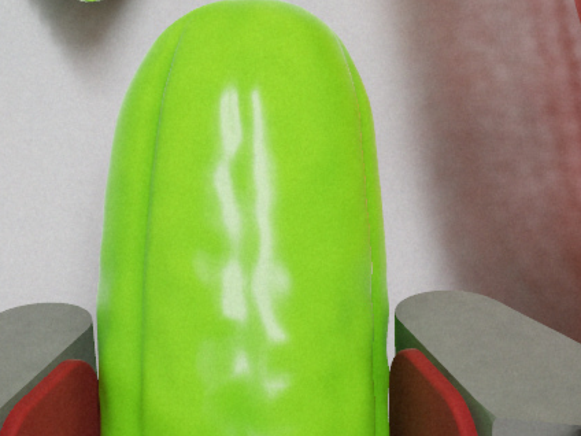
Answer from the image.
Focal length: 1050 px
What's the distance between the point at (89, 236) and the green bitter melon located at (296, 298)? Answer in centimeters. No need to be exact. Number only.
12
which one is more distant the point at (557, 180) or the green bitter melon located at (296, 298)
point at (557, 180)
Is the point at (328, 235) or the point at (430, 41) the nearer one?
point at (328, 235)
